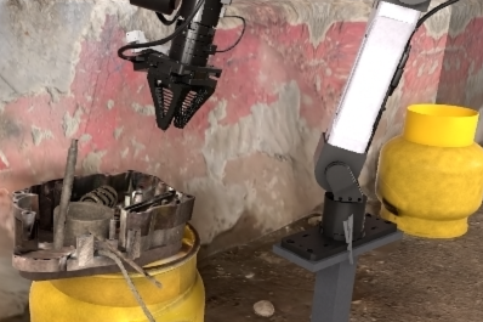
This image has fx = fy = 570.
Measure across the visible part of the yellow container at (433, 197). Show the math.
True span ~ 37.1 cm
Edges: (423, 236), (442, 104)
Span in pixels = sqrt((442 - 423)**2 + (236 - 104)**2) = 133 px
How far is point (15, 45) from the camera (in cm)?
90.2
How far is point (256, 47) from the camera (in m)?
1.254
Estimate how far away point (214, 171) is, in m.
1.287
